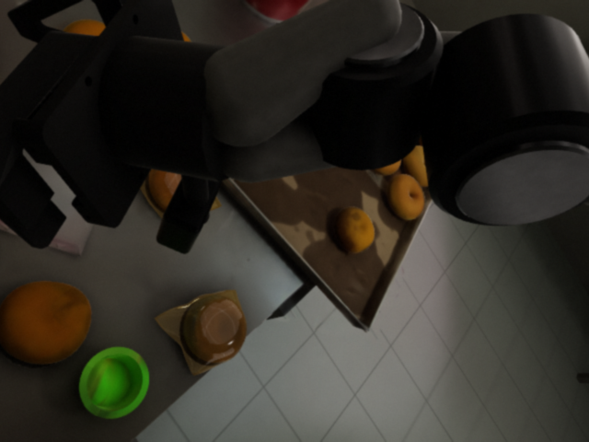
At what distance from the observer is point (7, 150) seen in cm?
15.1

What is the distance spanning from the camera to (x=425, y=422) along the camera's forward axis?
1813 mm

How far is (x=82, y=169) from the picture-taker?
0.553ft

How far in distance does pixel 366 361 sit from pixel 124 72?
1.708 m

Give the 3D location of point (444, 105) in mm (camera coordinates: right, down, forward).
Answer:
(55, -42, 162)

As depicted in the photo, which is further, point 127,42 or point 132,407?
point 132,407

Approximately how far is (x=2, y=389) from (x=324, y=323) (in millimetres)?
1317

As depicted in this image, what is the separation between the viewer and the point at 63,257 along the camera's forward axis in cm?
48.9

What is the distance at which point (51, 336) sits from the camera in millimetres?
429

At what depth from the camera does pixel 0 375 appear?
1.393 ft

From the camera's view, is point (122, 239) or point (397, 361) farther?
point (397, 361)

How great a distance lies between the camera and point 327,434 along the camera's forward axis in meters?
1.521

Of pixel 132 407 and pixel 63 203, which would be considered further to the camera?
pixel 63 203

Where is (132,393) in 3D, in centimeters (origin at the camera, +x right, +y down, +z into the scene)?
(-17.6, 18.8, 47.0)

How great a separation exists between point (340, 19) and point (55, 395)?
0.469 metres

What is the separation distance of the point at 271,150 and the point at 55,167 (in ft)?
0.274

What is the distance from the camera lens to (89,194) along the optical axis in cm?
17.6
